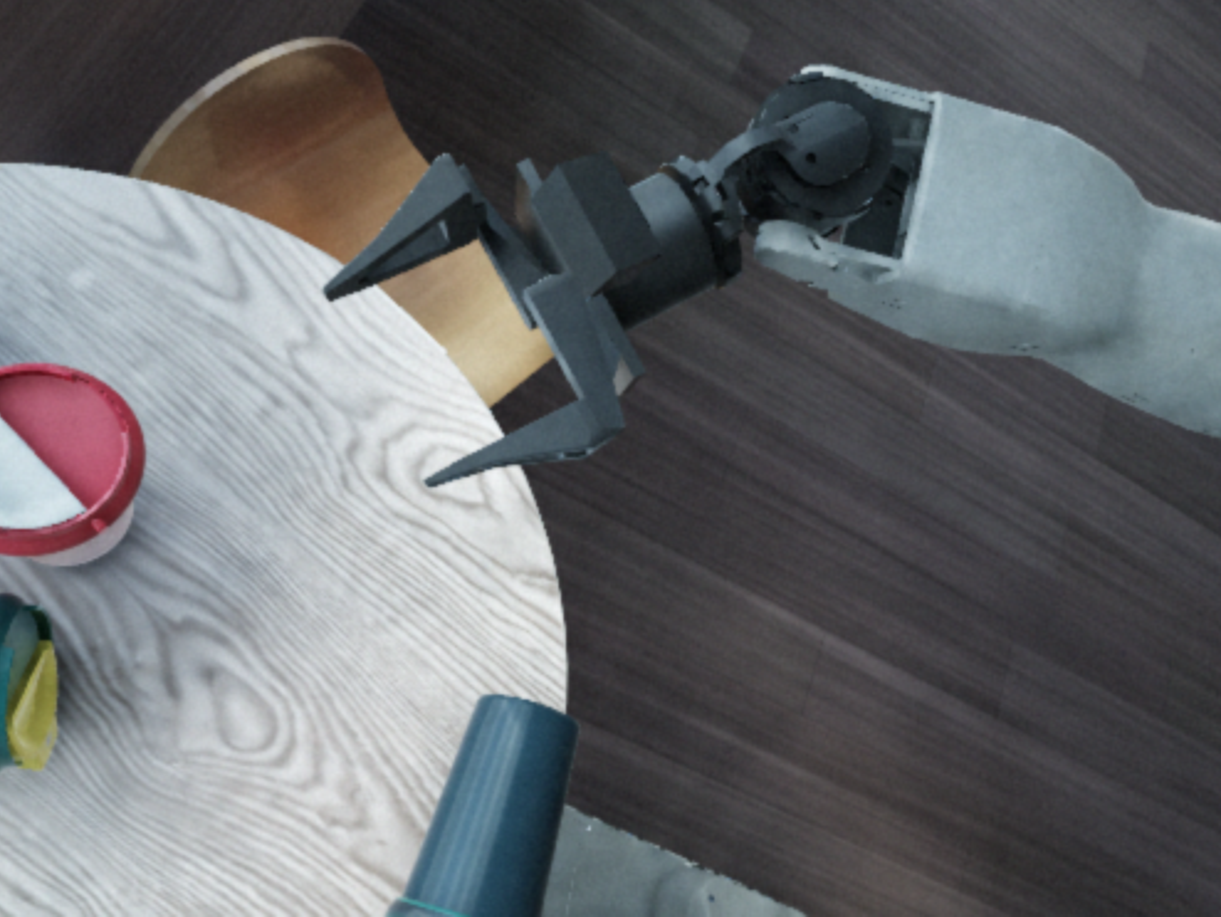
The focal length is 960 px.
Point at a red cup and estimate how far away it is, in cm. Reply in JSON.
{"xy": [50, 446], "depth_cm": 41.8}
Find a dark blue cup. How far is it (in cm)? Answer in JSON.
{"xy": [525, 794], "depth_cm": 51.7}
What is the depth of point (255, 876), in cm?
52.1
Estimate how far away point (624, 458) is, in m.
1.86
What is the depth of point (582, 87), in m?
2.05
